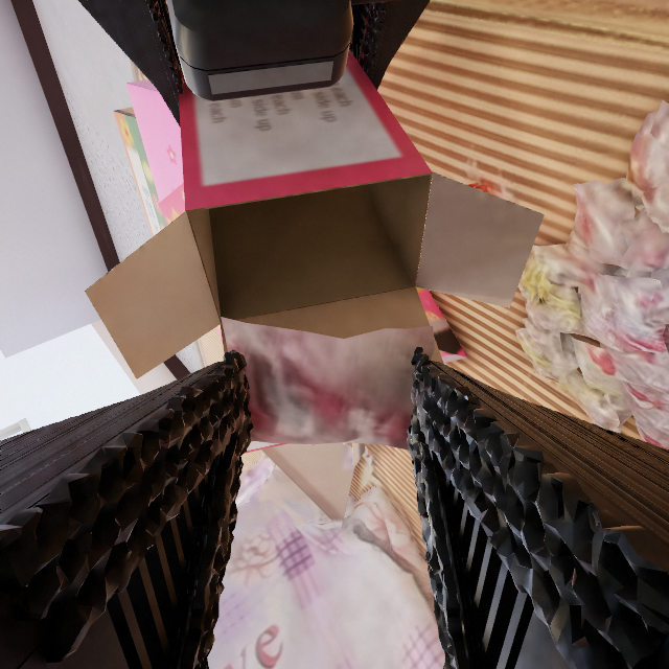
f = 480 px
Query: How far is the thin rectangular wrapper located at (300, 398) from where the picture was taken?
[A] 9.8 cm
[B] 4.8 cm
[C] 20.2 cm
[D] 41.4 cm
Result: A
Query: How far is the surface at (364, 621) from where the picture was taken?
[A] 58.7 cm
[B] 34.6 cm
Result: A
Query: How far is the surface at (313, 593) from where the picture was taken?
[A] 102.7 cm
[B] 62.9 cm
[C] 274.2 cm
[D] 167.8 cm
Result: B
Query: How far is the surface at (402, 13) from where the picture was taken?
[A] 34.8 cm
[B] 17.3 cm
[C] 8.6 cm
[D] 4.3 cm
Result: B
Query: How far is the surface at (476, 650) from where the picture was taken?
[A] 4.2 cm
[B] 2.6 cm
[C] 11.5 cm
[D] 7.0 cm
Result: D
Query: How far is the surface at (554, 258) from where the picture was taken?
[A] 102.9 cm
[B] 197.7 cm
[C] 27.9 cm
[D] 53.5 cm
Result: C
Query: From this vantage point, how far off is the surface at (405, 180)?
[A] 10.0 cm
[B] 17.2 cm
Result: B
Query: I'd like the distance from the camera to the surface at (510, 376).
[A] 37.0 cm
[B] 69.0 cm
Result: A
